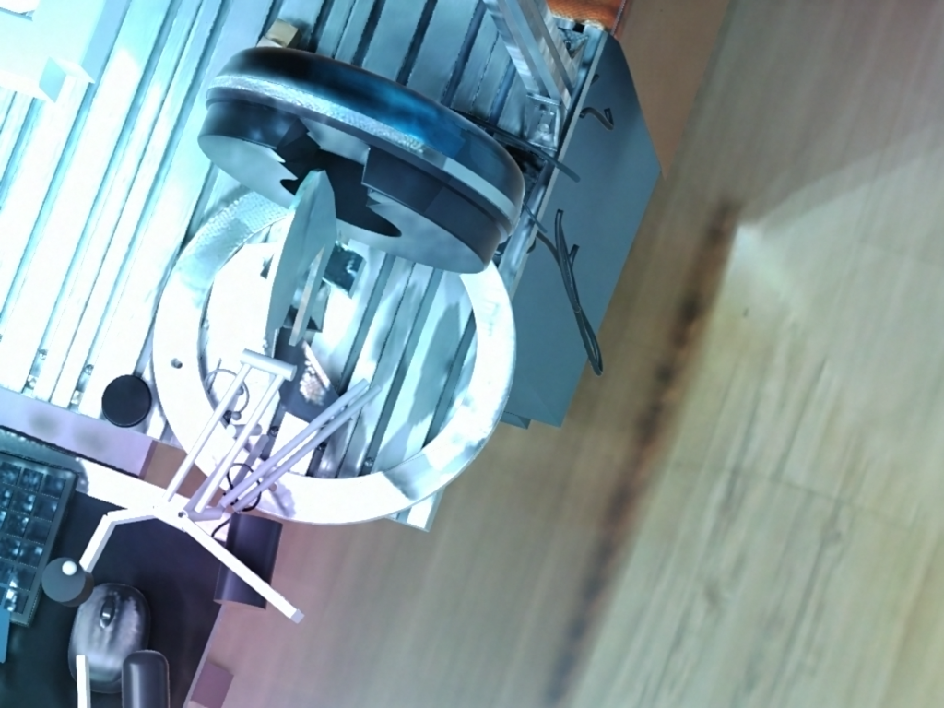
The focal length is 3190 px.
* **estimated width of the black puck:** 0.04 m
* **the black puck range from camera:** 2.51 m
